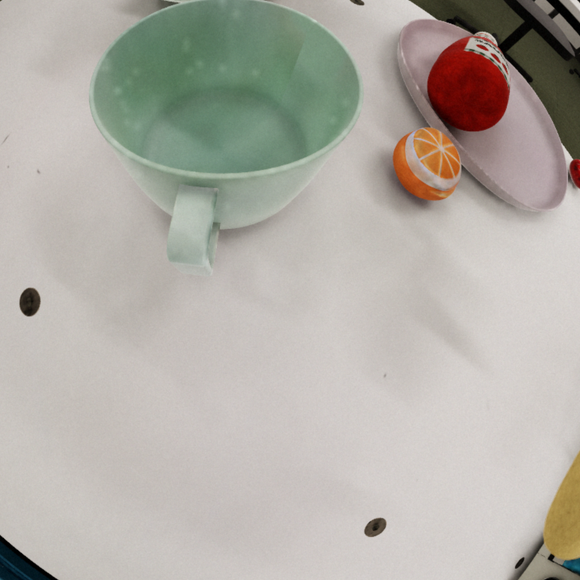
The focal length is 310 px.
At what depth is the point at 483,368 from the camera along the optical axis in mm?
223

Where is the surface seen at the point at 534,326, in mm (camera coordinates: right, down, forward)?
(244, 34, 244)

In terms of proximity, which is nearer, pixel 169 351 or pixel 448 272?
pixel 169 351

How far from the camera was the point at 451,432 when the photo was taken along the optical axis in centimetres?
21.0

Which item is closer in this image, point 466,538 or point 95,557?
point 95,557

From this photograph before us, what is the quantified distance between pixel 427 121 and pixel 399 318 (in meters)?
0.181

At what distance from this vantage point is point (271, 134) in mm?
203

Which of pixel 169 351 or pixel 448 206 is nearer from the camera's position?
pixel 169 351

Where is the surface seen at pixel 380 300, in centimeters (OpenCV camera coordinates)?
(6.2, 0.7, 20.8)

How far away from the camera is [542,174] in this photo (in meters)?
0.275

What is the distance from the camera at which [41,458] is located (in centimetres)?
14.5

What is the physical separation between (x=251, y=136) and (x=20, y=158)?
18.6cm

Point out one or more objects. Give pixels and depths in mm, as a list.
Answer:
- orange (419, 161): 190 mm
- red sauce bottle (469, 63): 171 mm
- green mug (189, 102): 192 mm

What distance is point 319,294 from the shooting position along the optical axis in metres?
0.199

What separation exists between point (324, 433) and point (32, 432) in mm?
204

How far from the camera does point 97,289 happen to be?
170 millimetres

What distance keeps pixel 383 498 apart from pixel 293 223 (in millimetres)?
212

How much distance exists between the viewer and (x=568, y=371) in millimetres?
255
